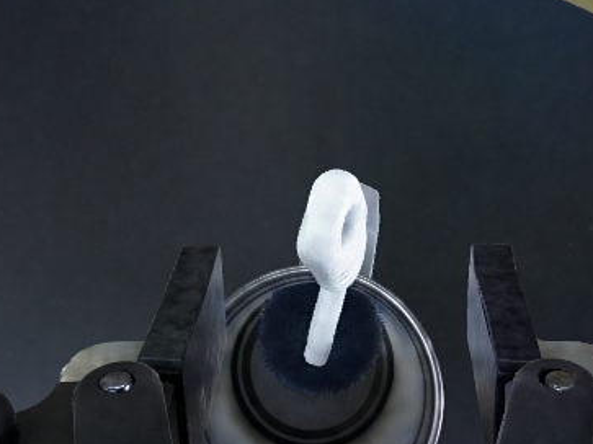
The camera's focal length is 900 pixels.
1. Tell me: pixel x=59, y=438 or pixel x=564, y=175, which is nearer the camera? Reply in plain English.
Depth-wise, of pixel x=59, y=438 and pixel x=564, y=175, the nearer is pixel x=59, y=438.
2. Pixel x=577, y=428 further away than pixel x=450, y=412?
no
3. Along the viewing direction, how far away is pixel x=120, y=239? (in cm) Reply in plain English.
The distance between the lens and pixel x=120, y=239 is 53.1cm.
4. Depth to pixel x=391, y=185, please. (in cm) Reply in plain English.
The distance between the camera and pixel x=391, y=185 comes out to 53.1cm.
5. Compute the depth of pixel x=311, y=98 in camera coordinates. (in cm) Reply in plain English.
Pixel x=311, y=98 has a depth from the camera of 53.8cm.
6. What's the straight distance from pixel x=120, y=239 over to pixel x=311, y=98? (in cm) Reply in plain English.
The straight-line distance between pixel x=120, y=239 and pixel x=311, y=98 is 13.9cm.
